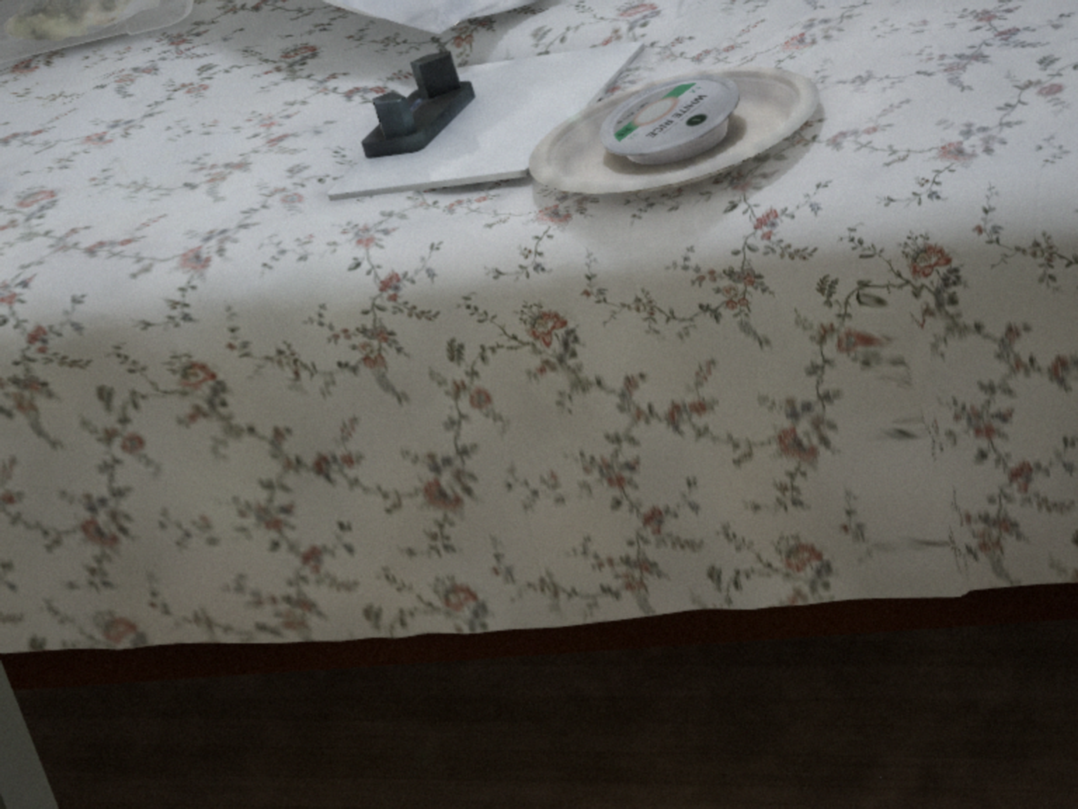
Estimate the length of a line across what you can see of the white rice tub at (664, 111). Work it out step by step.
Physical span ≈ 12.3 cm
Edge pixels: (602, 144), (739, 98)
Span in pixels = √((739 − 602)² + (144 − 98)²) = 145 px
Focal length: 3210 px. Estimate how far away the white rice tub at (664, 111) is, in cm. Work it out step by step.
Distance = focal length × physical span / span in pixels = 3210 × 12.3 / 145 = 272.3 cm
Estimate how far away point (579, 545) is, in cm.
283.3
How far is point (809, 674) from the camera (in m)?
3.43
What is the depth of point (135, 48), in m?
3.36
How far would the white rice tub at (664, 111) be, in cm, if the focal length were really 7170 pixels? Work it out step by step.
Distance = focal length × physical span / span in pixels = 7170 × 12.3 / 145 = 608.2 cm
